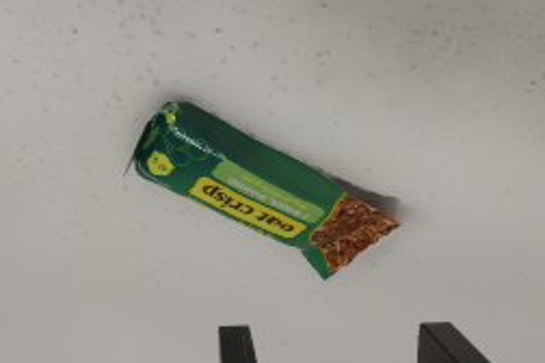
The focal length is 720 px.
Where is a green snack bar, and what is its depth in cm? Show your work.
Pixel: (232, 176)
Edges: (142, 131), (369, 252)
Span in pixels = sqrt((369 - 142)^2 + (252 - 131)^2) = 257 px
Physical span: about 12.8 cm
Distance from the camera = focal length * physical span / span in pixels = 720 * 12.8 / 257 = 35.9 cm
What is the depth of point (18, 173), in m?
0.39
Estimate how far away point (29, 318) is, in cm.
50.6
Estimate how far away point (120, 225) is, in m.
0.41
